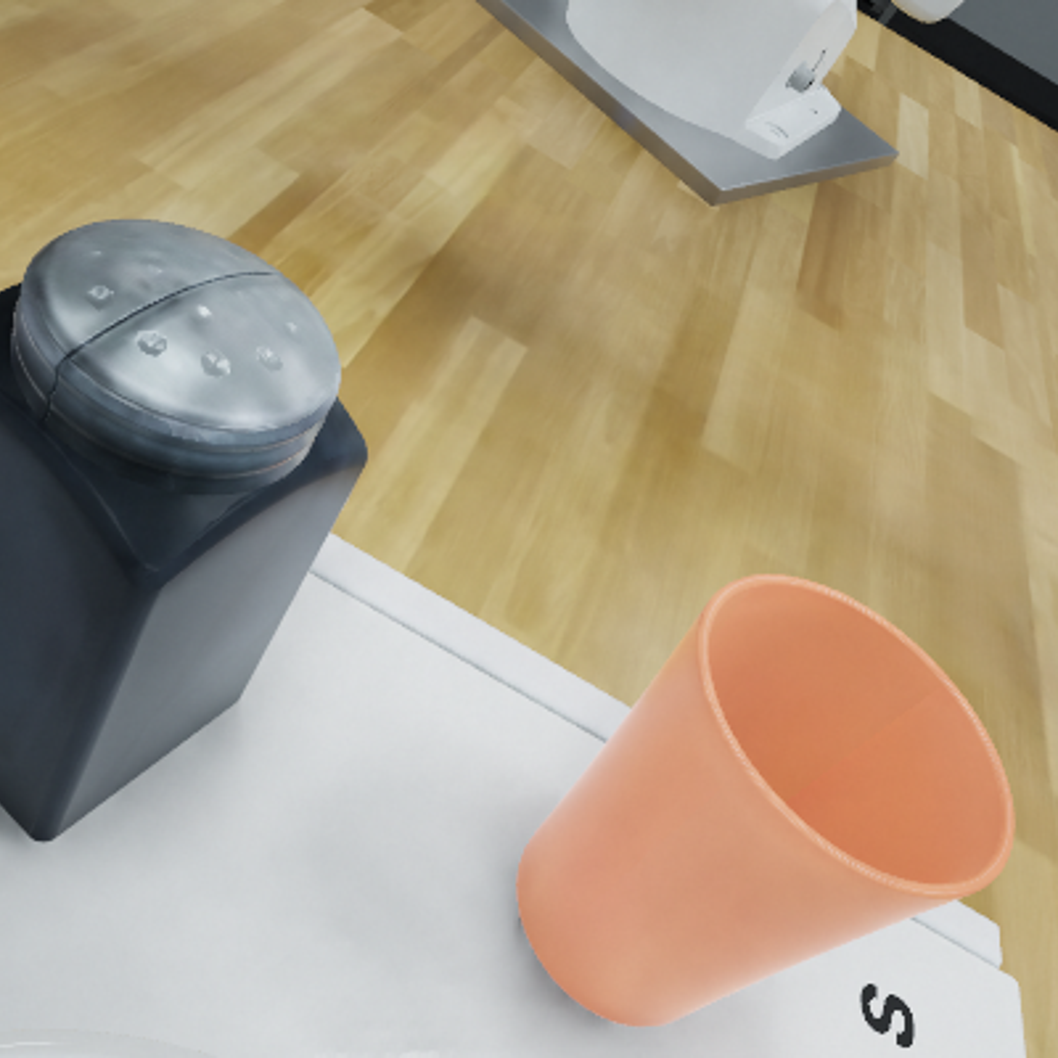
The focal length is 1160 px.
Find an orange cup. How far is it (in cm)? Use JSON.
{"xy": [747, 860], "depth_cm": 11.9}
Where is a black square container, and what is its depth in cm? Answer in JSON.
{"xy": [162, 601], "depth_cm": 10.7}
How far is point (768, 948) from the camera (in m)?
0.13
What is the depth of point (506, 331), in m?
0.47
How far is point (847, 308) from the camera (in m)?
0.63
